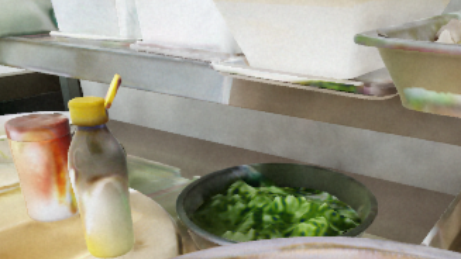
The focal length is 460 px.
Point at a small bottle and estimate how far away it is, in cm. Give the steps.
Position in the image: (100, 203)
Endpoints: (92, 95), (106, 258)
Span in the image = sqrt((106 - 92)^2 + (258 - 95)^2) = 164 px
True span: about 15.7 cm
Distance = focal length * true span / span in the image = 460 * 15.7 / 164 = 44.0 cm
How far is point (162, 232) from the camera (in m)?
0.513
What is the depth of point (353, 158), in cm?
81.0
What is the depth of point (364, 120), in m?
0.414
